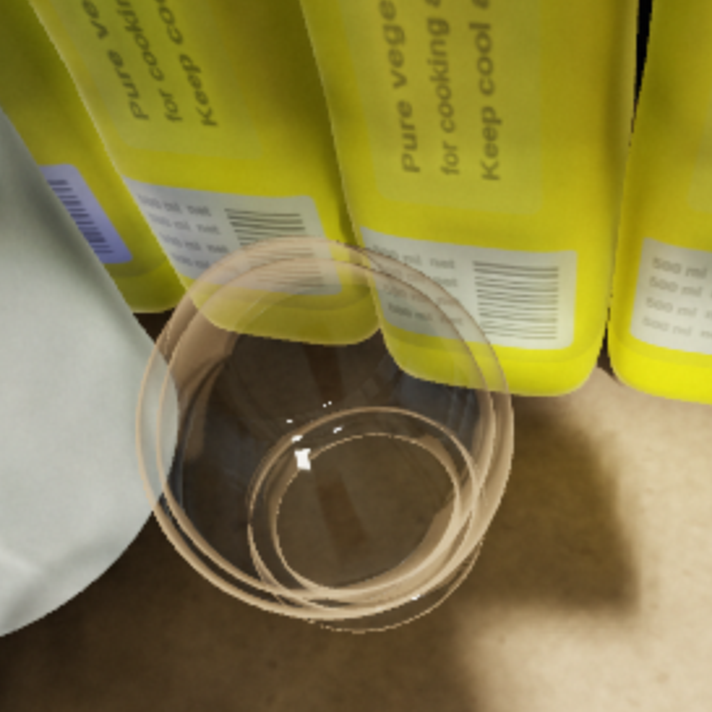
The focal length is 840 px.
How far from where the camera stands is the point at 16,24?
19.1 cm

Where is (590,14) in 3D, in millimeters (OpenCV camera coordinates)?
(36, -52, 133)

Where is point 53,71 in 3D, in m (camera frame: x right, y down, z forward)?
(-0.064, -0.060, 0.200)

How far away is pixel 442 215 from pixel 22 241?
7.9 centimetres

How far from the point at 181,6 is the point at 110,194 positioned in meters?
0.072

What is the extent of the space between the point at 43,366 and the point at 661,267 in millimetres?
126

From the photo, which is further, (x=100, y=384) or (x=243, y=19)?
(x=100, y=384)

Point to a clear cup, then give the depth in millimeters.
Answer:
(337, 494), 138 millimeters

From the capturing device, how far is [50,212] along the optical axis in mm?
183

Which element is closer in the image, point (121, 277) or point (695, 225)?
point (695, 225)

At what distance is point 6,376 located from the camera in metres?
0.166

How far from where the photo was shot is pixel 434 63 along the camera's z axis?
0.145 m

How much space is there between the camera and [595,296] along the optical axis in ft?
0.619

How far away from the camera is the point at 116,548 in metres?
0.214

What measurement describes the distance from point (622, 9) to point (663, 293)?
0.205ft

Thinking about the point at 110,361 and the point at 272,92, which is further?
the point at 110,361

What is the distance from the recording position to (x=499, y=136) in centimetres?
15.3

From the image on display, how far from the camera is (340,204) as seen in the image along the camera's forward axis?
0.658 ft
